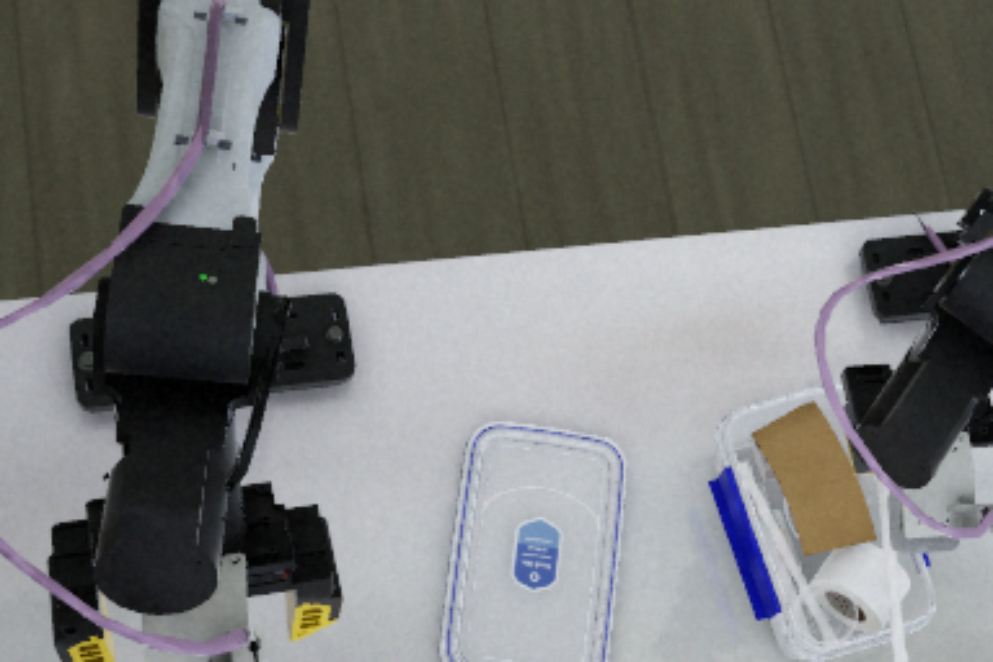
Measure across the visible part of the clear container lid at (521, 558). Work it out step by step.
Actual span ≈ 12.6 cm
Opposite edges: (450, 550), (617, 569)
Span in pixels = √((617 - 450)² + (569 - 550)²) = 168 px
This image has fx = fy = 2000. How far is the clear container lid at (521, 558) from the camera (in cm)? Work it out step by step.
Depth = focal length × actual span / span in pixels = 2000 × 12.6 / 168 = 150.0 cm
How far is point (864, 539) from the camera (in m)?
1.50
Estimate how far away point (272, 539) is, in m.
1.07
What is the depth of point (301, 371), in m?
1.48
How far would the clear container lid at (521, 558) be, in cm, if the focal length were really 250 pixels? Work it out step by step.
Depth = focal length × actual span / span in pixels = 250 × 12.6 / 168 = 18.8 cm
